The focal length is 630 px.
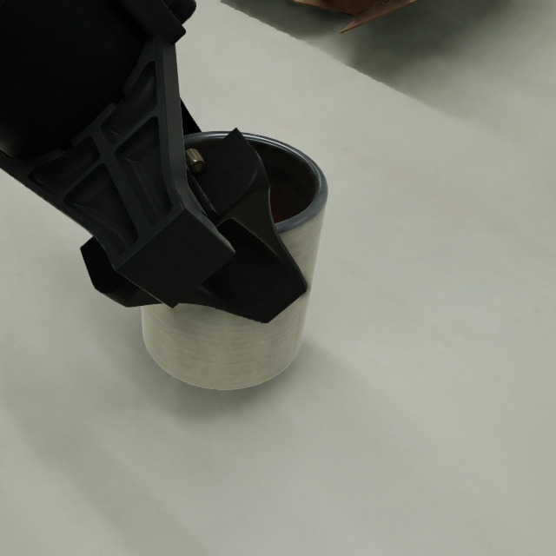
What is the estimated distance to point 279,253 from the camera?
19.8 cm

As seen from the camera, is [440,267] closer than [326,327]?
No

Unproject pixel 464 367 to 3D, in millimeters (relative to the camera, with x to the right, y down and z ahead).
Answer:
(89, 43, 301)

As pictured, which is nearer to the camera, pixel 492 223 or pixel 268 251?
pixel 268 251

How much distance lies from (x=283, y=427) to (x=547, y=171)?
23.7 cm

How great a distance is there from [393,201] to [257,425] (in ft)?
0.533

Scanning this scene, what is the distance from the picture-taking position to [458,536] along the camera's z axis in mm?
251

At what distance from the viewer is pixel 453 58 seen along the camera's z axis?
0.468m

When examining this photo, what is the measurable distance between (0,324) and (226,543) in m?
0.159

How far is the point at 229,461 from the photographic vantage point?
0.889 feet

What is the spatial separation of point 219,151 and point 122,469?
0.525 feet

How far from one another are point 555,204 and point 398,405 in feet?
0.557

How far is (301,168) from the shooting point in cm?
24.7

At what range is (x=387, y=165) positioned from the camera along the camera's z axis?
39.3 cm

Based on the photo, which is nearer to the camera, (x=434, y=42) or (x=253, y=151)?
(x=253, y=151)

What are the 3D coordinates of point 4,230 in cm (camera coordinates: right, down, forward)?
(-15.5, -2.7, 35.7)

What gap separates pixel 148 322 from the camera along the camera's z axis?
0.826 feet

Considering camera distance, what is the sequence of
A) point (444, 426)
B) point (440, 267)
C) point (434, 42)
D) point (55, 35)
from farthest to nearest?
point (434, 42), point (440, 267), point (444, 426), point (55, 35)

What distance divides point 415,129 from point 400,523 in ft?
0.846

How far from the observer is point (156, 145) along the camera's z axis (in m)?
0.153

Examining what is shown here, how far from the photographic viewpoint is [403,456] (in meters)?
0.273

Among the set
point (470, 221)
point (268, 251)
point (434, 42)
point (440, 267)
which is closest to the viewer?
point (268, 251)

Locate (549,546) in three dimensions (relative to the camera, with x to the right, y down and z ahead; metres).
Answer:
(0.107, 0.106, 0.249)
